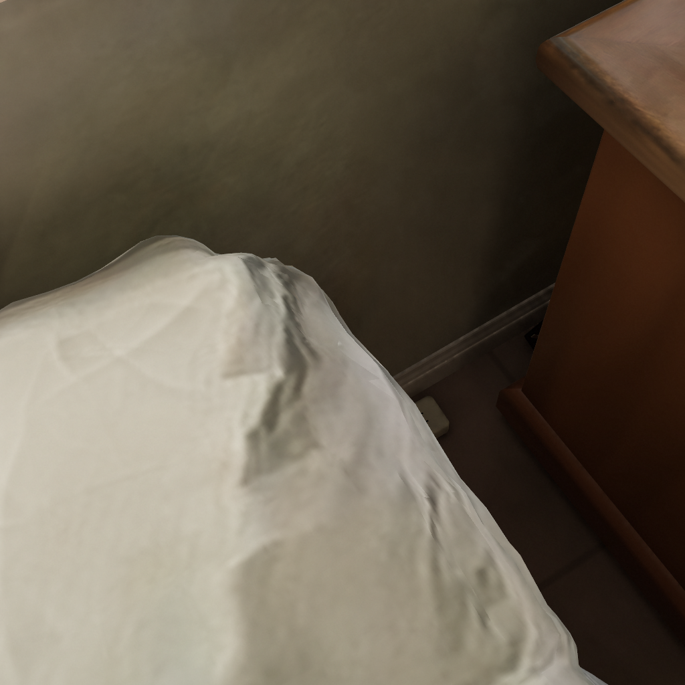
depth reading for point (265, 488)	32.4 cm
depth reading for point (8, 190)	45.8 cm
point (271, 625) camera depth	30.0 cm
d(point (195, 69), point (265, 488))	27.6 cm
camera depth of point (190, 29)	43.9 cm
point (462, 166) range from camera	70.4 cm
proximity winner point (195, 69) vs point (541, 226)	Point (195, 69)
